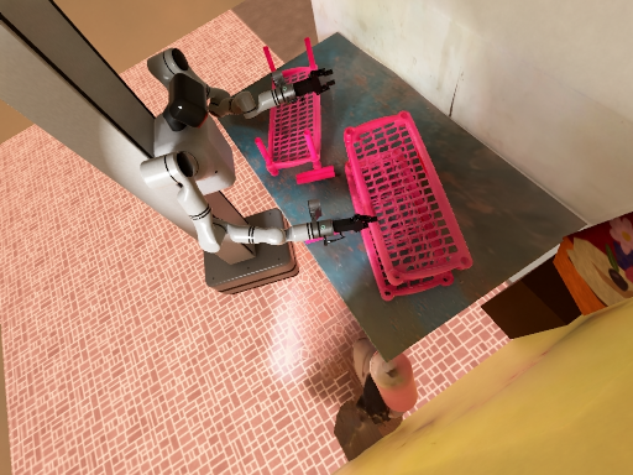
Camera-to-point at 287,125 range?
143.0 centimeters
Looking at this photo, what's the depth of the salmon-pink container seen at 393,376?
116.5 centimeters
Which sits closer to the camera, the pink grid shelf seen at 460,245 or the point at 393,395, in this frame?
The pink grid shelf seen at 460,245
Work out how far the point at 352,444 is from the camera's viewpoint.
143.5 centimeters
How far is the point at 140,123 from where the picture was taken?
94.0 centimeters
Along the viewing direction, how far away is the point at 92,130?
80.0 centimeters
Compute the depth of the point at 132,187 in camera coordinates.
101.6 centimeters
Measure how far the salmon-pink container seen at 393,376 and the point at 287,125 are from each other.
118.8 centimeters
